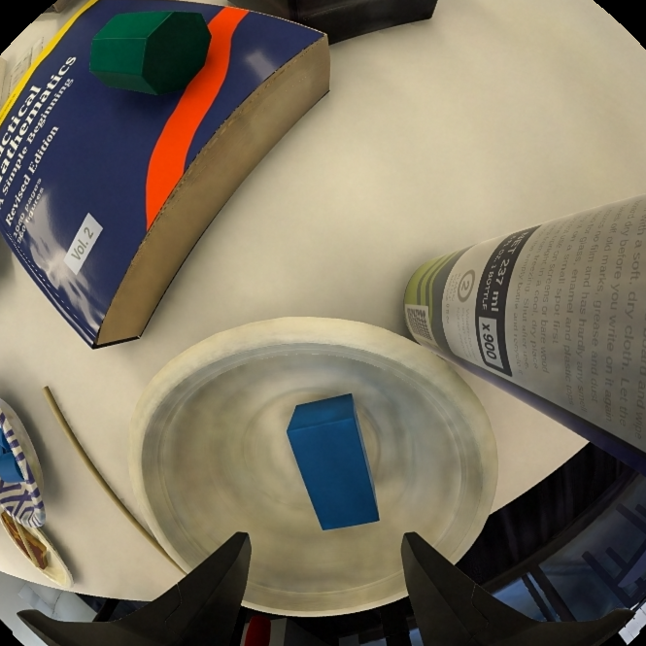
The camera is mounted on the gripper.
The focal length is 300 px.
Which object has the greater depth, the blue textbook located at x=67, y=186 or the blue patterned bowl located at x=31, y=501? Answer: blue patterned bowl
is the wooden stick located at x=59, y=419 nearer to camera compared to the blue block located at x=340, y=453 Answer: No
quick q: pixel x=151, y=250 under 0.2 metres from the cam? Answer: Yes
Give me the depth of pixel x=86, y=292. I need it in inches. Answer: 4.1
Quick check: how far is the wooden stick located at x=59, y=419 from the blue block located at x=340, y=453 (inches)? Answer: 8.1
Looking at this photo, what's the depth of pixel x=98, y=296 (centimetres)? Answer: 10.4
